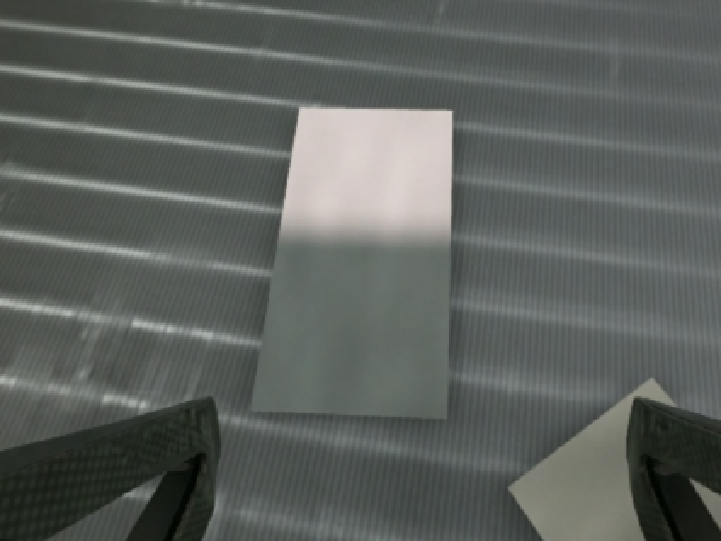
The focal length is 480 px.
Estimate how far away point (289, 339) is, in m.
0.14
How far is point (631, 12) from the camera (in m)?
0.19
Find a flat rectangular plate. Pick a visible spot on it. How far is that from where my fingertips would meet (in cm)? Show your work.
Where the fingertips would meet: at (419, 428), depth ≈ 10.1 cm
Flat rectangular plate: at (374, 201), depth ≈ 15.6 cm
Forward = object depth − fingertip depth = 15.6 − 10.1 = 5.5 cm
Right of the fingertips ≈ -1.4 cm
Down from the fingertips ≈ -5.6 cm
Distance = √(forward² + right² + down²) = √(5.5² + (-1.4)² + (-5.6)²) = 8.0 cm
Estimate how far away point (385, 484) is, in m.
0.13
